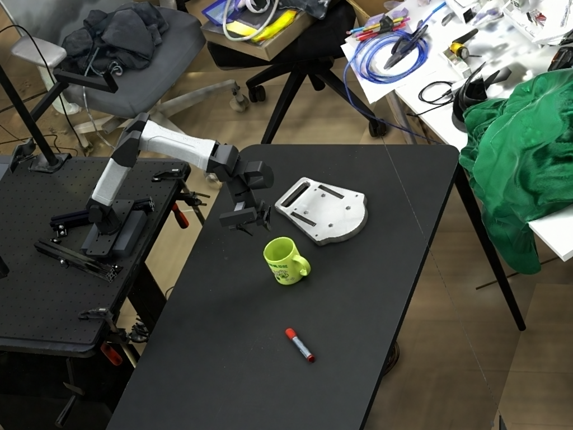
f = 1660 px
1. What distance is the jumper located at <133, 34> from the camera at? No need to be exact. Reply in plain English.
In this image, the depth of the jumper located at <133, 34> is roughly 19 feet.
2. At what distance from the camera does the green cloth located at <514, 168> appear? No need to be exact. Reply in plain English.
The range from the camera to the green cloth located at <514, 168> is 14 feet.
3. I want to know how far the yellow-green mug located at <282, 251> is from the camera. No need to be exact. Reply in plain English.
The estimated depth of the yellow-green mug located at <282, 251> from the camera is 14 feet.
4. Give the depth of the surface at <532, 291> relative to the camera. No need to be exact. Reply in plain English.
The surface at <532, 291> lies at roughly 17 feet from the camera.
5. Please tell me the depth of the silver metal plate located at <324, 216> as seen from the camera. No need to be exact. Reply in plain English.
The distance from the camera to the silver metal plate located at <324, 216> is 15 feet.
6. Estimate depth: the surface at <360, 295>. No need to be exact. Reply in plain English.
From the lens, the surface at <360, 295> is about 14 feet away.
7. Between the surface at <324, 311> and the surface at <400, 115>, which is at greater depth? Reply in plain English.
Ranking the surface at <324, 311> and the surface at <400, 115> by depth, the farther comes out as the surface at <400, 115>.
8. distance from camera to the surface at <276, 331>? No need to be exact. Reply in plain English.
The distance from the camera to the surface at <276, 331> comes out to 14 feet.
